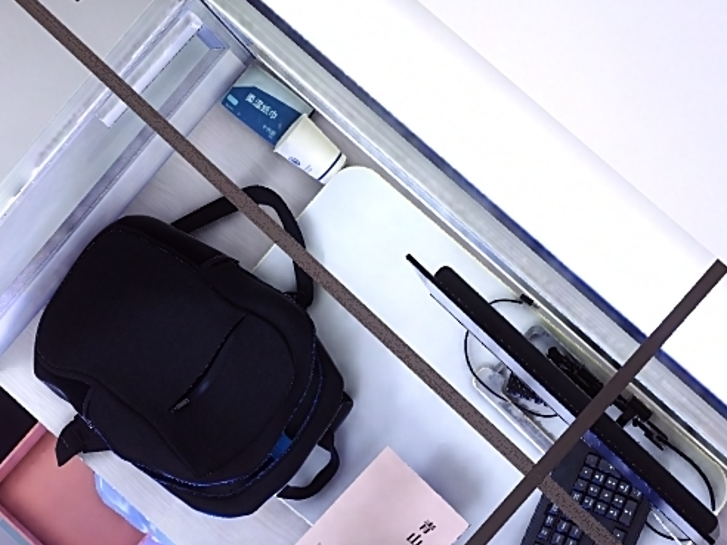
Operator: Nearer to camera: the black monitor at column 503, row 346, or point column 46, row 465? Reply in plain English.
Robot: Pretty sure it's the black monitor at column 503, row 346.
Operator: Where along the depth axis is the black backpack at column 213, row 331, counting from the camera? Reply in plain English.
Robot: Somewhere near 14.3 feet.
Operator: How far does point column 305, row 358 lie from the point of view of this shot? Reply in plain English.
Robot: Around 14.2 feet.
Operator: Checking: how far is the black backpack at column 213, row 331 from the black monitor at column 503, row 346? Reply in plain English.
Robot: It's about 1.8 feet.
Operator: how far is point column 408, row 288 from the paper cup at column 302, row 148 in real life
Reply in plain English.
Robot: 0.8 feet or so.
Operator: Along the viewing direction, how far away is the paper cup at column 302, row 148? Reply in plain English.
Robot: Around 14.6 feet.
